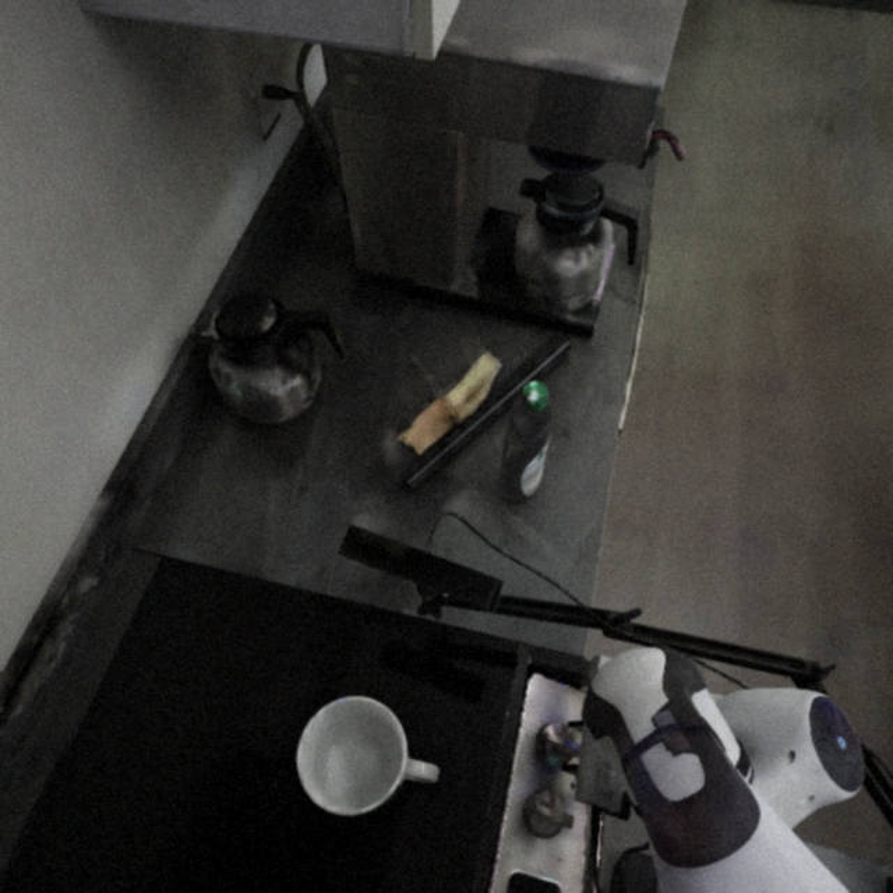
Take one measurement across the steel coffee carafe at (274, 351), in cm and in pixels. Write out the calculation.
Actual size ~ 19.2 cm
Endpoints: (215, 382), (332, 321)
Size in pixels = sqrt((332 - 215)**2 + (382 - 321)**2) = 132 px
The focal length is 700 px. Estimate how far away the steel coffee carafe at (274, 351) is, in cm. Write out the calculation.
Depth = focal length * actual size / size in pixels = 700 * 19.2 / 132 = 101.8 cm
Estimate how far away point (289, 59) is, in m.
1.221
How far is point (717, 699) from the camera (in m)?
0.632
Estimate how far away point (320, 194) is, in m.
1.358
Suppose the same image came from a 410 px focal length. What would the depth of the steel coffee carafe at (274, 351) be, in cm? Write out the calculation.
Depth = focal length * actual size / size in pixels = 410 * 19.2 / 132 = 59.6 cm
